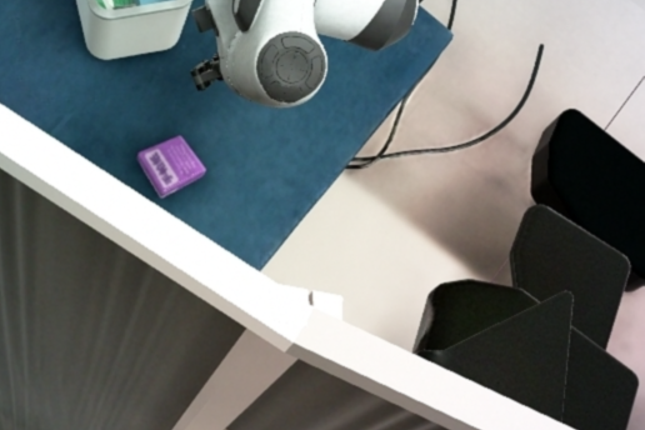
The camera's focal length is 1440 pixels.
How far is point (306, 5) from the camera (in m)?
1.419
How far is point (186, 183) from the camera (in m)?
1.926
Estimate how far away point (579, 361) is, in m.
2.214
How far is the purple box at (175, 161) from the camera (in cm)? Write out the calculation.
Actual size ≈ 7.0 cm
Opposite edges: (147, 177), (193, 152)
Size in the image = √((193 − 147)² + (177 − 152)²) = 52 px
Distance = focal length × actual size ÷ size in the image = 1440 × 7.0 ÷ 52 = 193.8 cm
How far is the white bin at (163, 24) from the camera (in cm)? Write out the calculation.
Actual size ≈ 13.4 cm
Opposite edges: (82, 28), (182, 28)
Size in the image = 182 − 82 = 100 px
Distance = focal length × actual size ÷ size in the image = 1440 × 13.4 ÷ 100 = 193.0 cm
